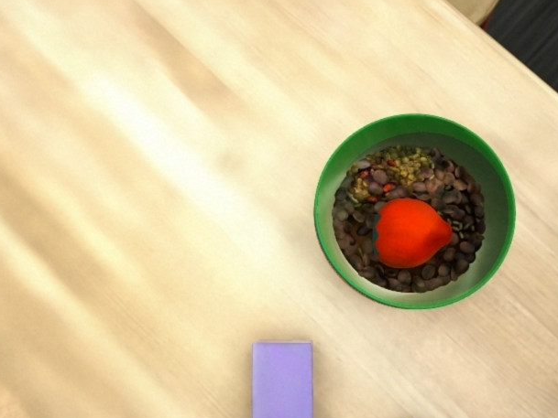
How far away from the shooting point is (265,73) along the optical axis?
18.82 inches

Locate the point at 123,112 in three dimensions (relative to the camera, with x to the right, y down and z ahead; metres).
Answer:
(-0.115, -0.072, 0.481)

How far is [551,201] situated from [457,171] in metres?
0.082

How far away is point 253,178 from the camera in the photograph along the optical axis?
18.35 inches

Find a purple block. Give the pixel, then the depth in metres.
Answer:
(291,384), 0.404 metres

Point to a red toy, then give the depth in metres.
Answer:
(400, 245), 0.385 metres

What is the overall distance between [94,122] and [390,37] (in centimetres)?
22.7

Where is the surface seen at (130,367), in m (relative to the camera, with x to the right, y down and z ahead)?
(-0.103, 0.110, 0.452)

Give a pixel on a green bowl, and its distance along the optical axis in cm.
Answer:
(483, 160), 40.2 cm

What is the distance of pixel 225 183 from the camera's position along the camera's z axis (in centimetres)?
46.7

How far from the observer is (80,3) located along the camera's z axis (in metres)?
0.498

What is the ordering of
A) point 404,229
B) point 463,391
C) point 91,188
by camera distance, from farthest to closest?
1. point 91,188
2. point 463,391
3. point 404,229

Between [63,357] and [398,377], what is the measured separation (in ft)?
0.764

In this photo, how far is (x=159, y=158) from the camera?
47.4 centimetres

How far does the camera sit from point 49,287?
0.465m

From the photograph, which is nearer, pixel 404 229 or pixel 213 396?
pixel 404 229

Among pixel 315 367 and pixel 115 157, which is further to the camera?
pixel 115 157

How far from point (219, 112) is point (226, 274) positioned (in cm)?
12.0

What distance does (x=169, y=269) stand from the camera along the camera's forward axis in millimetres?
460

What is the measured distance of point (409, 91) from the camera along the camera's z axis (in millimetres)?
468
